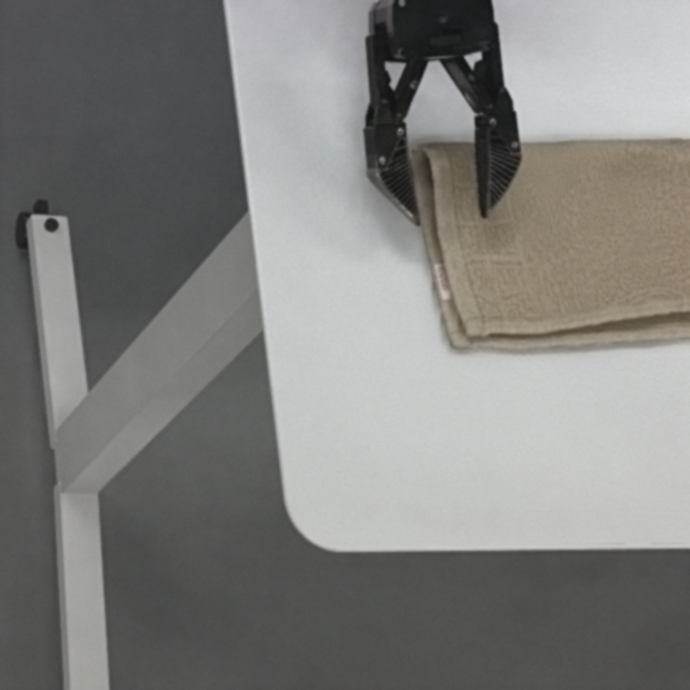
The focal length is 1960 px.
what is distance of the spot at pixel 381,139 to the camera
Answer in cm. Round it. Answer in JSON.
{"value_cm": 143}
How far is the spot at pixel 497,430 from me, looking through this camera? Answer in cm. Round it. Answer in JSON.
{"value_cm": 145}
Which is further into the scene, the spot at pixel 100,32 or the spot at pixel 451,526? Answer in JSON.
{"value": "spot at pixel 100,32"}
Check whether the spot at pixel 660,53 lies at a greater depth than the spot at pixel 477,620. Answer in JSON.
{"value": false}
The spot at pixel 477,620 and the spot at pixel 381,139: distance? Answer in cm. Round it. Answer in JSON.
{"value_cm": 101}
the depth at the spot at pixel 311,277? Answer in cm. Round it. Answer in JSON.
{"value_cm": 143}
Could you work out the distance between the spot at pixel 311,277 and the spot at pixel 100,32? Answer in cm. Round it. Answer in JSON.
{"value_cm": 104}
